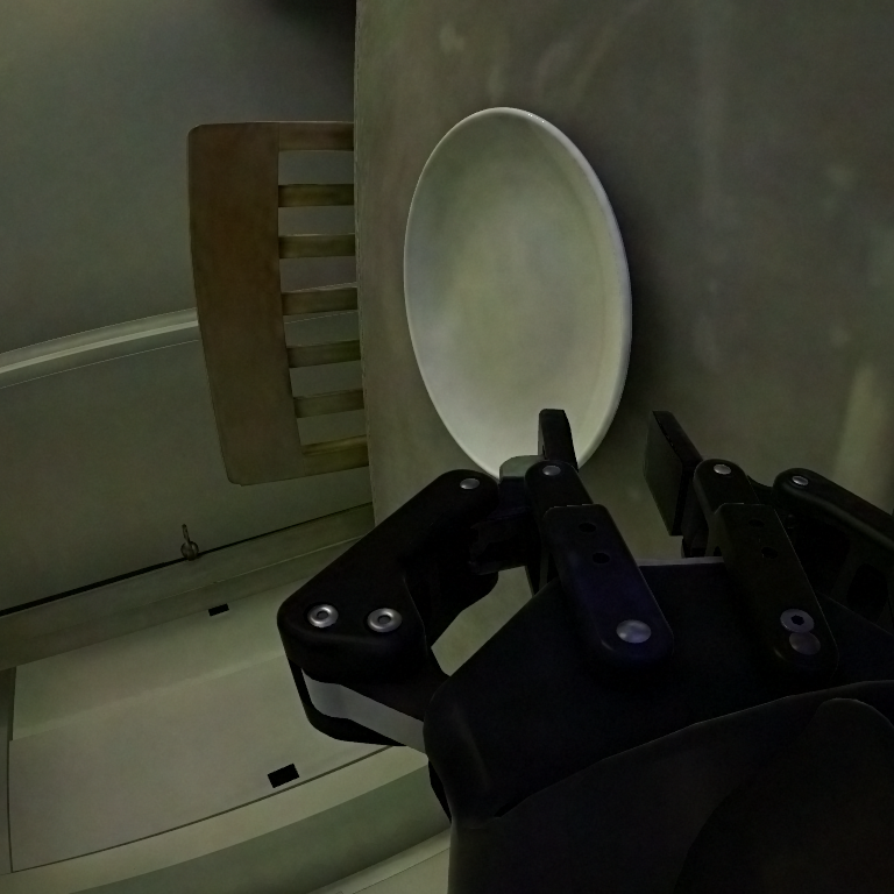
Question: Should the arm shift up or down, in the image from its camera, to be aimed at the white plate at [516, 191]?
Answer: up

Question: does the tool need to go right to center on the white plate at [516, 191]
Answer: no

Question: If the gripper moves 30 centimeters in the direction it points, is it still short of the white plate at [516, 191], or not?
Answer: no

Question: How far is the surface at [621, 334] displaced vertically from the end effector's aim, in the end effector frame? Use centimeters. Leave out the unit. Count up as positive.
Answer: +1.8

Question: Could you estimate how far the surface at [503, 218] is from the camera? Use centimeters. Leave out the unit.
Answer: 28.3

